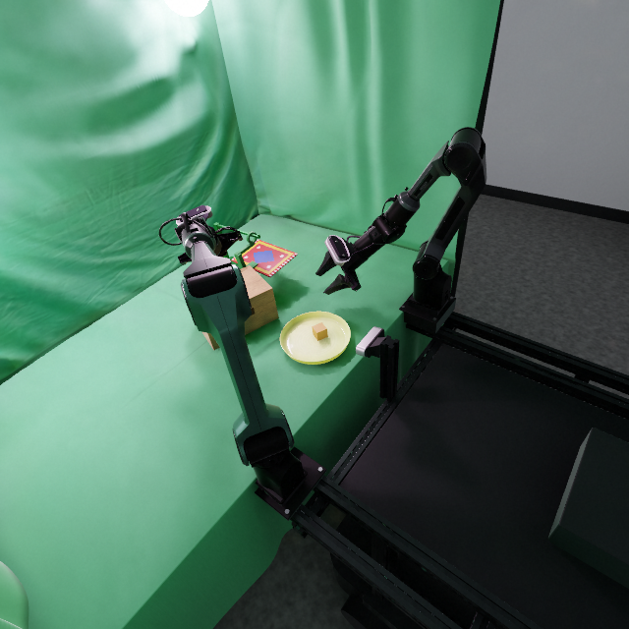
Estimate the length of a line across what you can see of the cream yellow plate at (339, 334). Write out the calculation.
Actual span ≈ 18.1 cm
Edge pixels: (280, 338), (349, 338)
Span in pixels = 349 - 280 = 69 px
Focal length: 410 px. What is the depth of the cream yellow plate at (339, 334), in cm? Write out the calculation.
Distance from the camera = focal length · actual span / span in pixels = 410 · 18.1 / 69 = 107.6 cm
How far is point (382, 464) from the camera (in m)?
0.87
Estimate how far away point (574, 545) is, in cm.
68.8
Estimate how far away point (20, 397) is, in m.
1.03
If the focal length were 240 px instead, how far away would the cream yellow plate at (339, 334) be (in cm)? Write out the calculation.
Distance from the camera = focal length · actual span / span in pixels = 240 · 18.1 / 69 = 63.0 cm
